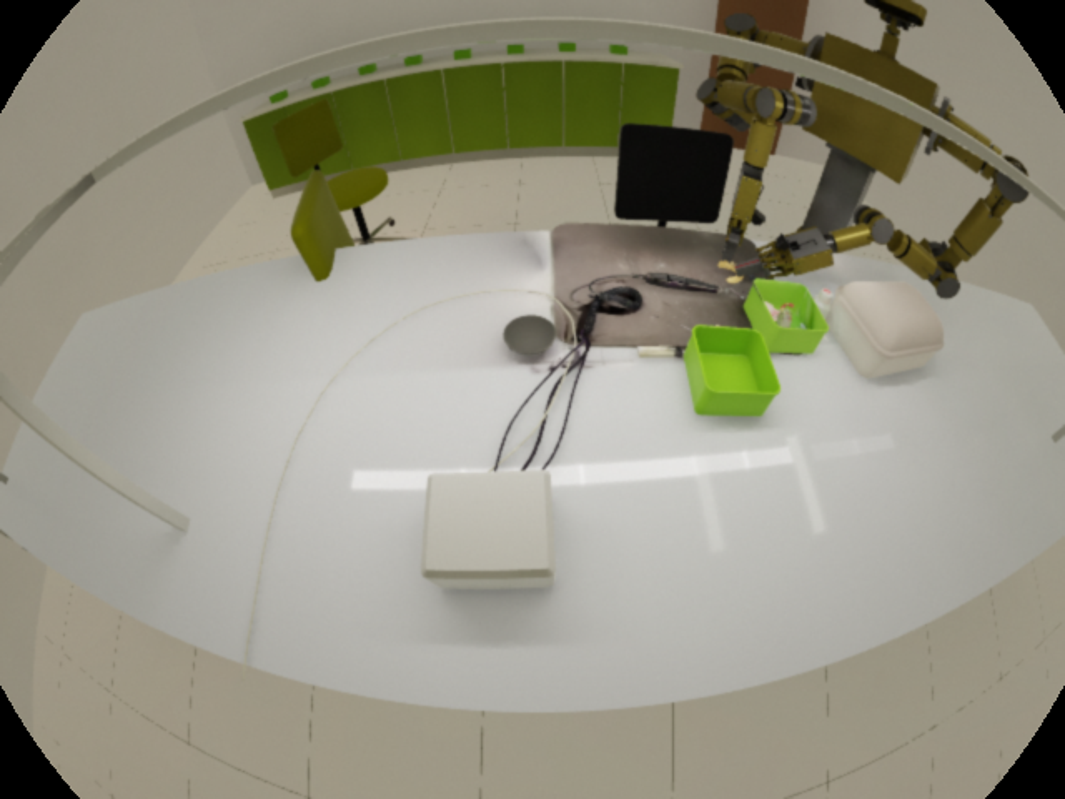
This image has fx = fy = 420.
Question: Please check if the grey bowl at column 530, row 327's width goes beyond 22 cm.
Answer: no

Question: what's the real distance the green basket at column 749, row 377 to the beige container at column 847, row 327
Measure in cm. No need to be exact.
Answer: 28 cm

